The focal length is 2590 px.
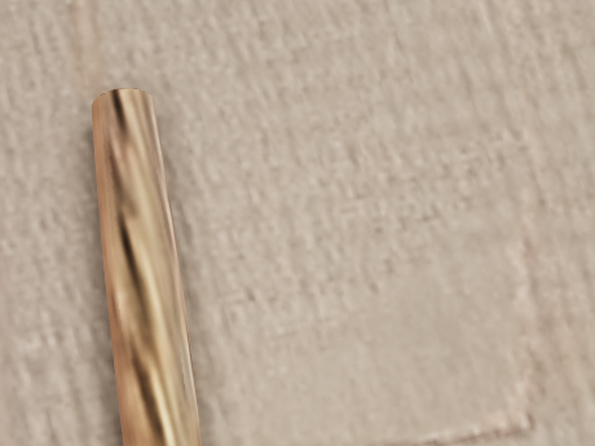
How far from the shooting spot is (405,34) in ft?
2.455

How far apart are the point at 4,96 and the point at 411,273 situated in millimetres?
127

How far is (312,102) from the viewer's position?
73.8 centimetres

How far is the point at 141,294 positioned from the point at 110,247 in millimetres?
18

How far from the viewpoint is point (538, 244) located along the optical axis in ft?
2.363

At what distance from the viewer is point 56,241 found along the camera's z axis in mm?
717

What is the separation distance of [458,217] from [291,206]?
1.84 inches

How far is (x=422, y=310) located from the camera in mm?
711

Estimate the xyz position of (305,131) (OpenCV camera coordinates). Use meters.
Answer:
(0.002, -0.026, 0.734)

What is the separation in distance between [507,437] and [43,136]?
156 millimetres

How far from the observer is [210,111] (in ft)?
2.413

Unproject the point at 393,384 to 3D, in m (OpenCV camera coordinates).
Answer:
(0.026, 0.044, 0.701)

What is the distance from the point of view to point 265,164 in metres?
0.729

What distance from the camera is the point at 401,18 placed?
2.463 feet

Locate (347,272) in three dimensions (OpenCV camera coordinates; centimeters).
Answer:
(1.4, 1.4, 71.5)

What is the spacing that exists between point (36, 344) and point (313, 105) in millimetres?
106

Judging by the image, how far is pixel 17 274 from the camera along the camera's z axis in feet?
2.336
